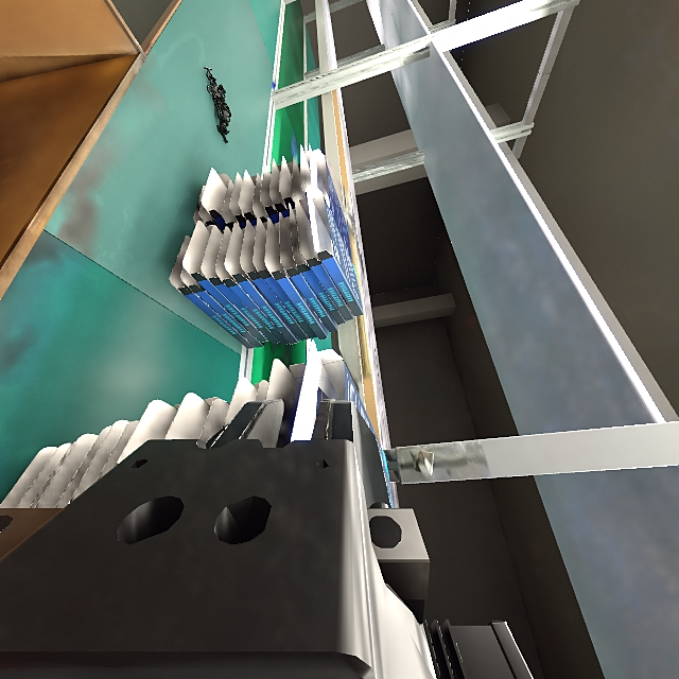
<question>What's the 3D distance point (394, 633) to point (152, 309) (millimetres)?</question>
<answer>362 mm</answer>
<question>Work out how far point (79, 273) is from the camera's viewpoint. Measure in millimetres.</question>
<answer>234 mm</answer>
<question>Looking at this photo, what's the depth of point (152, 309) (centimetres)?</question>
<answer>30.3 cm</answer>
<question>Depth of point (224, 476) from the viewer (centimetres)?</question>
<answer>3.4 cm</answer>
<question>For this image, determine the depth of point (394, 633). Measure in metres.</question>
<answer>0.027 m</answer>
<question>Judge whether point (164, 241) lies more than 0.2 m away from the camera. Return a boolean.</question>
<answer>true</answer>
